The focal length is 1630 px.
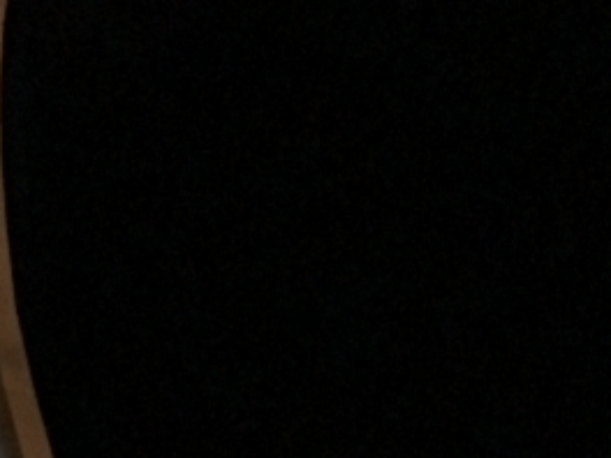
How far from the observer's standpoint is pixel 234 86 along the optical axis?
0.878 ft

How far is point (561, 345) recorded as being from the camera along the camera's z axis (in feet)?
0.865

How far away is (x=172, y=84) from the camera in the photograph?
26.5cm

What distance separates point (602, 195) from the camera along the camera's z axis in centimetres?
14.6

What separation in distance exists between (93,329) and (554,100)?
0.488 ft

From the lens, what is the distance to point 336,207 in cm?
28.8

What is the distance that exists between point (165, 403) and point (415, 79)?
0.068m

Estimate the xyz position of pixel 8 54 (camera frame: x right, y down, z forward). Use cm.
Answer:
(-2.4, -1.4, 13.1)

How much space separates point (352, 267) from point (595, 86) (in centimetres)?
15.0

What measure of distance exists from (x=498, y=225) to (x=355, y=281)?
0.027m

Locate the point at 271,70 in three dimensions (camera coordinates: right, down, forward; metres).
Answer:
(-0.005, -0.025, 0.264)

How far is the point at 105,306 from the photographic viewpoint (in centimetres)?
28.0

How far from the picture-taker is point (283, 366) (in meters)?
0.271

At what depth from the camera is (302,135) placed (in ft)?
0.928

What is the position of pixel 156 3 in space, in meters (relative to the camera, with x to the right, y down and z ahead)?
(-0.016, -0.024, 0.172)

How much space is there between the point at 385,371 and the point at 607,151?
0.135 meters

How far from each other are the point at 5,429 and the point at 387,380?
163mm

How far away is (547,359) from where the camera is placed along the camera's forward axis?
0.268m
